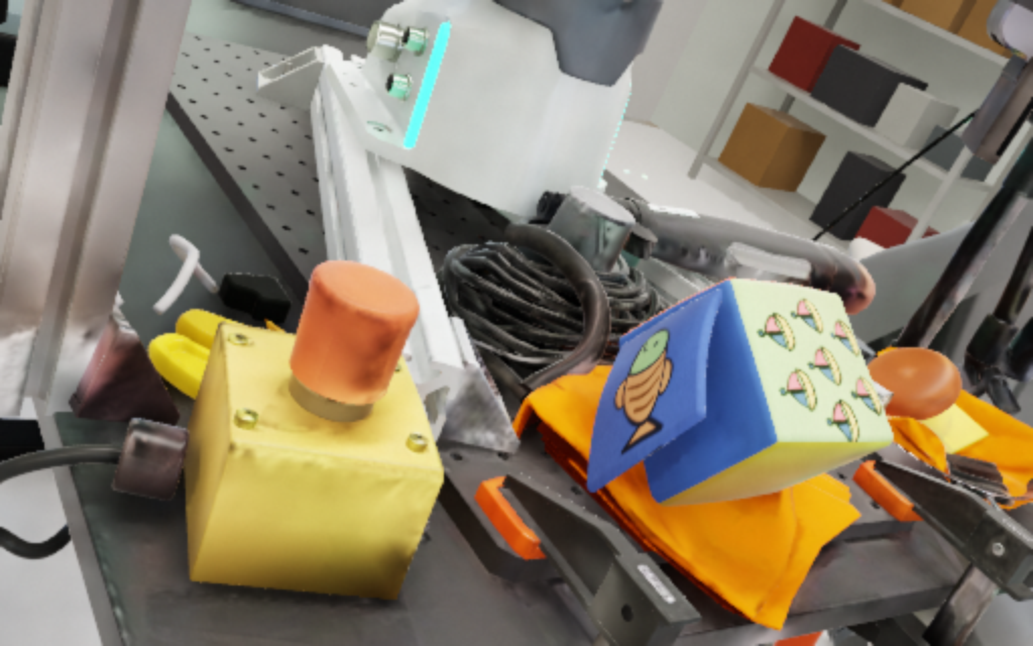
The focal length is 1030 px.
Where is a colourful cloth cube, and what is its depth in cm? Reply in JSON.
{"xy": [801, 380], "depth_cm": 42.5}
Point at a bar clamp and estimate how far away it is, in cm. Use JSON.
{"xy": [979, 525], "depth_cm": 52.8}
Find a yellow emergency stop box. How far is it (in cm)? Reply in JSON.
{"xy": [323, 414], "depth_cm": 34.4}
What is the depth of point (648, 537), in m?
0.431
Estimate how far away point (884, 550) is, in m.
0.548
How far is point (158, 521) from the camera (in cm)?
35.4
